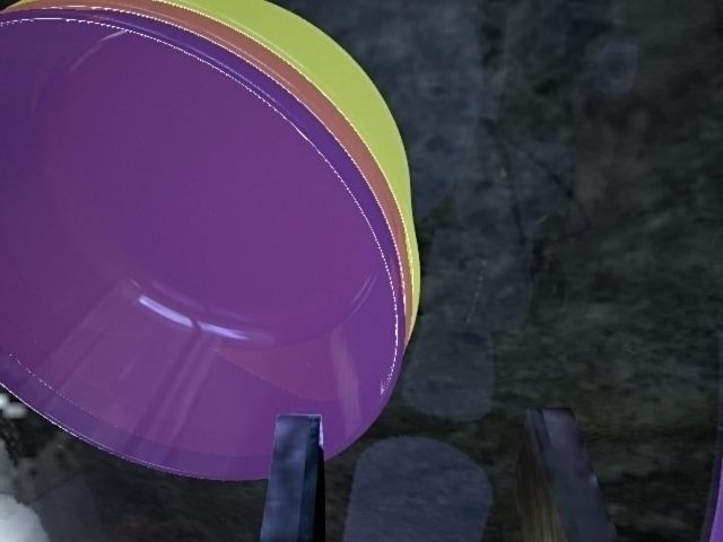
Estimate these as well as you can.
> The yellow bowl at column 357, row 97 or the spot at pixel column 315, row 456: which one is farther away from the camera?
The yellow bowl at column 357, row 97.
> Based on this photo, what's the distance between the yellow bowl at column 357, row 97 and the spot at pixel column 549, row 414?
3.0 inches.
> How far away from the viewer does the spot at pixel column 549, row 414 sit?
4.5 inches.
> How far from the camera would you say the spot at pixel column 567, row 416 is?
4.5 inches.
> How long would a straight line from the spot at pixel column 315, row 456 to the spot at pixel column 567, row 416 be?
1.6 inches.
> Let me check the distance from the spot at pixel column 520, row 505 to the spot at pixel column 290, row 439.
1.7 inches.
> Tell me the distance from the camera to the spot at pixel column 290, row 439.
4.3 inches.
